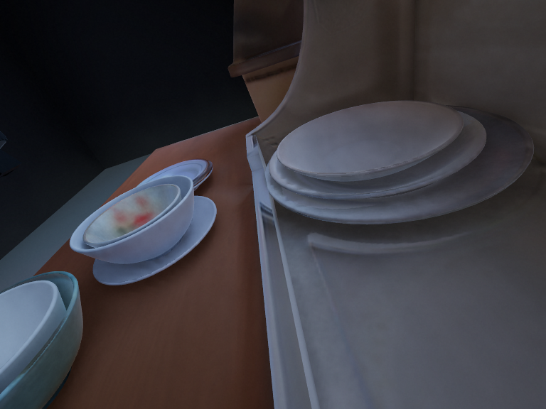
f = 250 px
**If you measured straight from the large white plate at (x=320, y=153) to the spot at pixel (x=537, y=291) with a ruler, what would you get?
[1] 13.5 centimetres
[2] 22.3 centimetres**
[2]

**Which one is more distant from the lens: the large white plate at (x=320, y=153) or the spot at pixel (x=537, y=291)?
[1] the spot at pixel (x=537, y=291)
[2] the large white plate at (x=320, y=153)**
[2]

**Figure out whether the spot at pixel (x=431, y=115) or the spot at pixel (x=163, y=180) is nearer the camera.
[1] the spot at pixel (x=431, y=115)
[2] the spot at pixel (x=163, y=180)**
[1]

